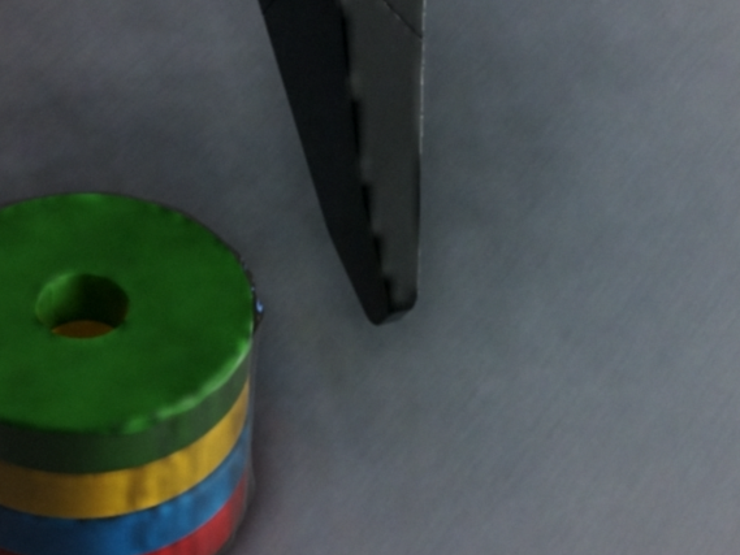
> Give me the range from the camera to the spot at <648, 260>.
15.0 inches.
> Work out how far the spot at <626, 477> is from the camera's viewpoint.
13.7 inches.
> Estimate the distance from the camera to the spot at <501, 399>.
14.1 inches.
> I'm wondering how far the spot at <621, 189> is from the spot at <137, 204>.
3.5 inches.
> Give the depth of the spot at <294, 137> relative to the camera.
15.6 inches.
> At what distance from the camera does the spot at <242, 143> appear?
15.5 inches.
